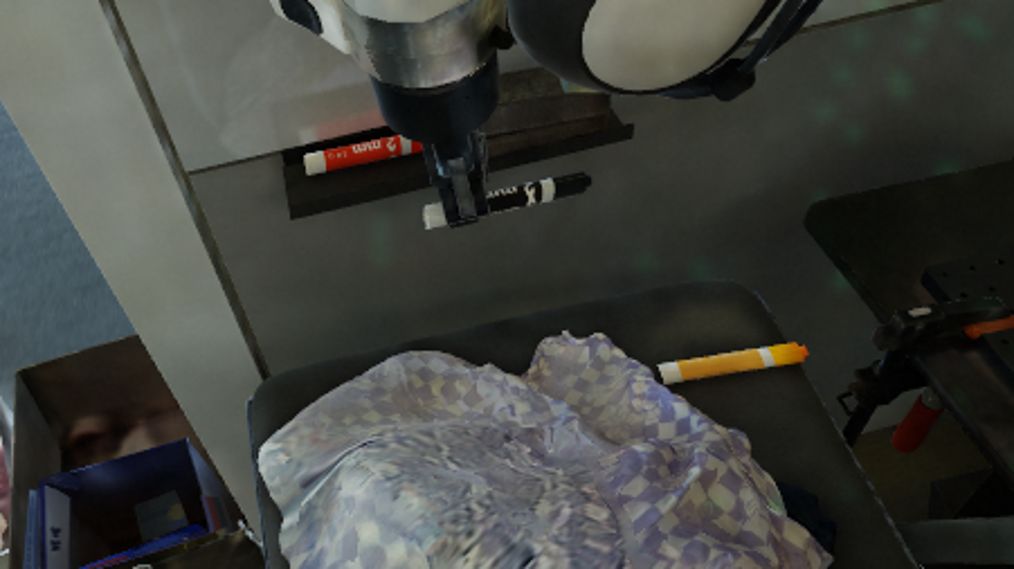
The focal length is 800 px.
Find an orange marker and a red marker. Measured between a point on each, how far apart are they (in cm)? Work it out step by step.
Orange marker: at (682, 372), depth ≈ 69.8 cm
Red marker: at (324, 160), depth ≈ 71.4 cm
Gap across the image ≈ 36.3 cm
Depth gap = 71.4 − 69.8 = 1.6 cm
Distance = √(gap across the image² + depth gap²) = √(36.3² + 1.6²) = 36.3 cm
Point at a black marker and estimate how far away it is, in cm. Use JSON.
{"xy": [560, 187], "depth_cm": 58.5}
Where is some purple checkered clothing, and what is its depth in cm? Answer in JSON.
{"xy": [457, 477], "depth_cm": 56.2}
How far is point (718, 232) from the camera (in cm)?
95.7
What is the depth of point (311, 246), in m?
0.820
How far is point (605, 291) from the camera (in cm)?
98.8
